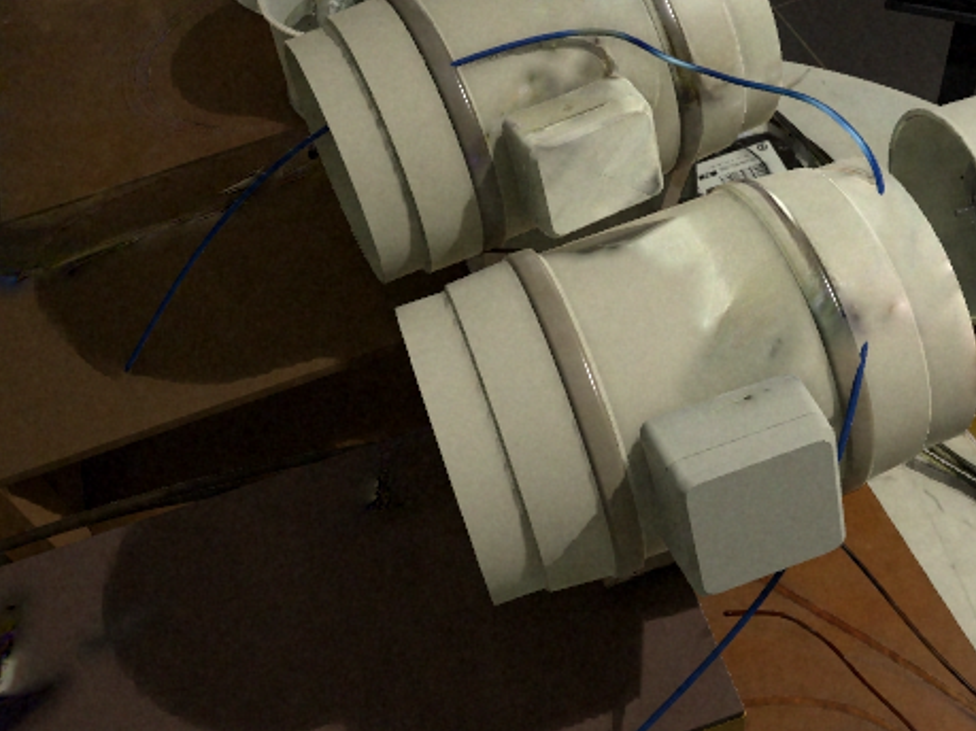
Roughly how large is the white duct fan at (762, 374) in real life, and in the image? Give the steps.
True size ≈ 30.5 cm
Edges: (451, 478), (967, 306)
Size in the image = √((967 - 451)² + (478 - 306)²) = 544 px
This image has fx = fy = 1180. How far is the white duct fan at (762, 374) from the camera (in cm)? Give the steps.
Distance from the camera = focal length · true size / size in the image = 1180 · 30.5 / 544 = 66.2 cm
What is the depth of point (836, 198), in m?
0.693
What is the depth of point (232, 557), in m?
0.860
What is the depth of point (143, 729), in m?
0.789
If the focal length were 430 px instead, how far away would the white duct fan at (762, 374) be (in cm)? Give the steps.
Distance from the camera = focal length · true size / size in the image = 430 · 30.5 / 544 = 24.1 cm
